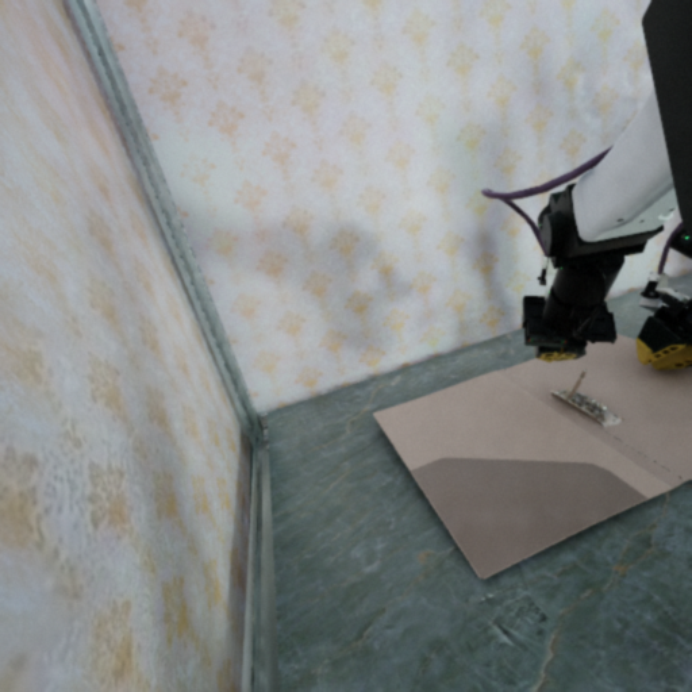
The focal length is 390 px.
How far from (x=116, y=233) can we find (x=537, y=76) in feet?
2.540

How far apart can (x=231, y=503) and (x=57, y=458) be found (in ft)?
1.213

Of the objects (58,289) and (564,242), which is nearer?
(58,289)

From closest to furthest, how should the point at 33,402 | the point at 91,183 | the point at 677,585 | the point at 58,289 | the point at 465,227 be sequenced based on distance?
the point at 33,402
the point at 58,289
the point at 677,585
the point at 91,183
the point at 465,227

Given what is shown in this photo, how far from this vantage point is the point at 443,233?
2.577 ft

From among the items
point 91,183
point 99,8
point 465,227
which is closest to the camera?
point 91,183

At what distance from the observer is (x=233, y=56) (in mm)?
618

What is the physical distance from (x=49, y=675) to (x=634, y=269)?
3.743ft

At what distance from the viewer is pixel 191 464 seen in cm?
46.7

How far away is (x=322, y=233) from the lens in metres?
0.736

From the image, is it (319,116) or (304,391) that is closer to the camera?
(319,116)

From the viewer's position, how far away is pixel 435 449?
1.787 ft

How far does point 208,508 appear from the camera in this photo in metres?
0.478

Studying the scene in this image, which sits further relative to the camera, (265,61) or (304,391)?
(304,391)

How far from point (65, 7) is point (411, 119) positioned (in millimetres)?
541

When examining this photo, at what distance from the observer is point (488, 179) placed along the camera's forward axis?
768 mm

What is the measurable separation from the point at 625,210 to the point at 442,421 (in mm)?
387

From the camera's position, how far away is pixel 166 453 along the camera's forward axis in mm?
409

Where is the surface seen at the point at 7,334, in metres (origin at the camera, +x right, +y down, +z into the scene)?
(-0.208, -0.007, 0.238)

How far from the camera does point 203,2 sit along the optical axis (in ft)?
1.930

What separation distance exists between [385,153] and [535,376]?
0.478 m

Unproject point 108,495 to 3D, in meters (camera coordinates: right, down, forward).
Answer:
(-0.176, 0.111, 0.287)

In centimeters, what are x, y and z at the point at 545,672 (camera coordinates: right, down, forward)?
(15.6, 25.6, 30.4)
